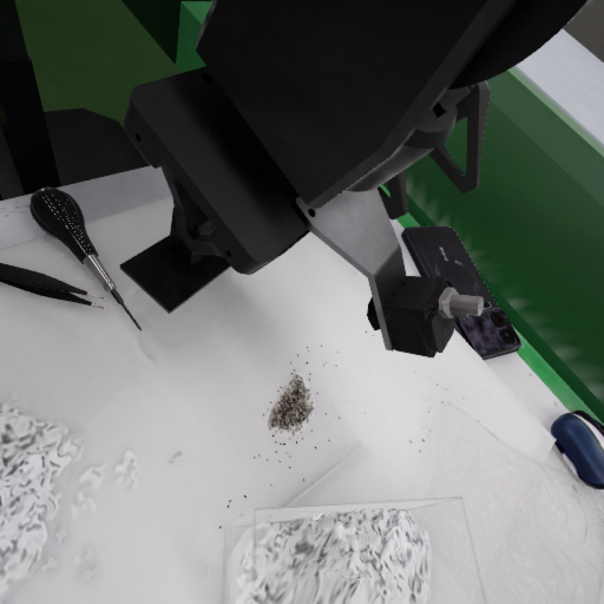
Pixel column 264, row 340 — depth in cm? -> It's roughly 28.4cm from the lens.
the depth at pixel column 131, row 156 in cm? -> Around 94.9cm.
what depth is pixel column 103, row 566 at
Measure in cm. -> Its depth is about 19.1cm.
Is pixel column 255, row 40 more remote from the camera than pixel column 223, row 518? Reply YES or NO. -> NO
Using depth, how far is the black screwdriver at column 66, row 224 from pixel column 103, row 566 in cm? -> Approximately 20.2cm.
